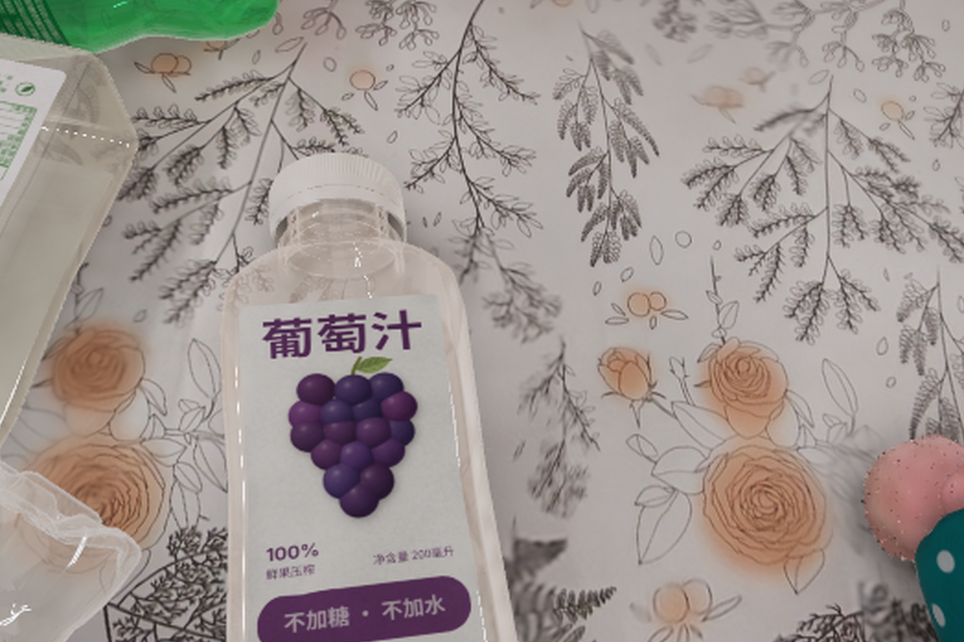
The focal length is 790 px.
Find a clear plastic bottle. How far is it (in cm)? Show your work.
Position in the image: (352, 482)
Endpoints: (228, 481), (481, 442)
Size in pixels = sqrt((481 - 228)**2 + (481 - 442)**2) = 256 px
Physical size ~ 6.1 cm
Depth = focal length * physical size / size in pixels = 790 * 6.1 / 256 = 18.8 cm
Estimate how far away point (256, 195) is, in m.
0.26
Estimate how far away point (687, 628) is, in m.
0.22
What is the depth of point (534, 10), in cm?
30.8
